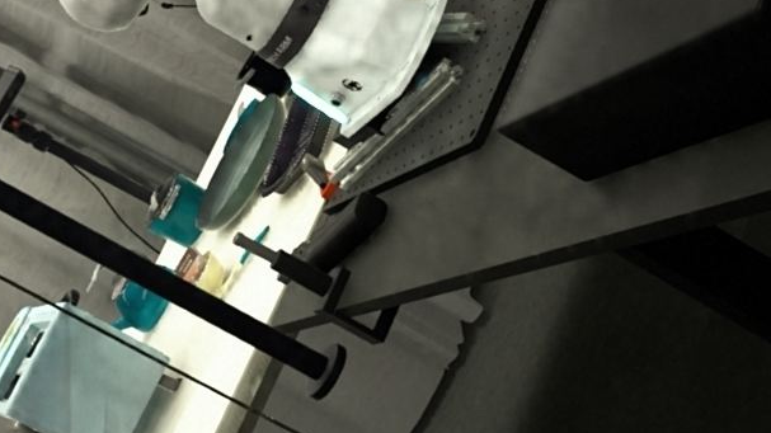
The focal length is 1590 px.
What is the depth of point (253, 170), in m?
2.438
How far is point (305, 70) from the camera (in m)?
1.837
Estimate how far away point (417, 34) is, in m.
1.768
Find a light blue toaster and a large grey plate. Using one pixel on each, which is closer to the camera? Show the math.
Light blue toaster: pixel (69, 372), depth ≈ 223.5 cm
Large grey plate: pixel (235, 169), depth ≈ 266.4 cm
Comparison: 223.5 < 266.4
Closer to the camera: light blue toaster
